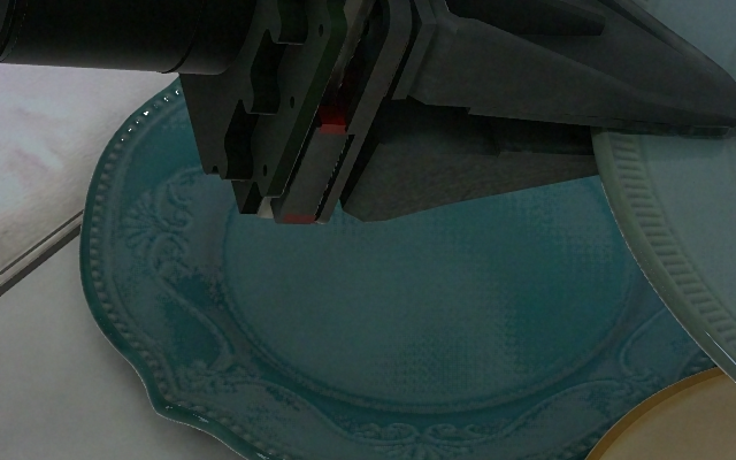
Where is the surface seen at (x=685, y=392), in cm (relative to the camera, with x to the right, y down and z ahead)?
(9.0, 4.6, 76.5)

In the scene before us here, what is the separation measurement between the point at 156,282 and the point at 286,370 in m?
0.049

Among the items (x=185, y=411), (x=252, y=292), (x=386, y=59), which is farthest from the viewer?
(x=252, y=292)

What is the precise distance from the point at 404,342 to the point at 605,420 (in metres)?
0.073

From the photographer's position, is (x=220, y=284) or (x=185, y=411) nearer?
(x=185, y=411)

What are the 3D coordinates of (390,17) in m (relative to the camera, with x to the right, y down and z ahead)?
(0.004, -0.040, 0.507)

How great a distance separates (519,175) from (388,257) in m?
0.288

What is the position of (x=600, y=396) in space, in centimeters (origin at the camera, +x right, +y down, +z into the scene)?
(6.7, 4.8, 78.2)

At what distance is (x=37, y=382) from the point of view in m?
0.814

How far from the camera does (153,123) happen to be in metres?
0.858

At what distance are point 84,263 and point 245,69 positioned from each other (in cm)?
29.2

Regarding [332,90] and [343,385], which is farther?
[343,385]

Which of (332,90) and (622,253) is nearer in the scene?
(332,90)

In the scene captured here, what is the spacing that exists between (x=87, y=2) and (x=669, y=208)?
12.1 cm

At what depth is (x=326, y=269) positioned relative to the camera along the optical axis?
83.3 cm

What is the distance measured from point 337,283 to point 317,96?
1.031 ft

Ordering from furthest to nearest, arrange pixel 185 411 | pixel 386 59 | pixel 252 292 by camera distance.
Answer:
pixel 252 292 → pixel 185 411 → pixel 386 59

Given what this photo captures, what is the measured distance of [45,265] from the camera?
0.847 metres

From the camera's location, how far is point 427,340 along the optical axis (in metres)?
0.812

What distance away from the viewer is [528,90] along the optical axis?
1.736ft

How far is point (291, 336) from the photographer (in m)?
0.815

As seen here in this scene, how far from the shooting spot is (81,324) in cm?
82.9

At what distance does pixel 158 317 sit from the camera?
31.71 inches
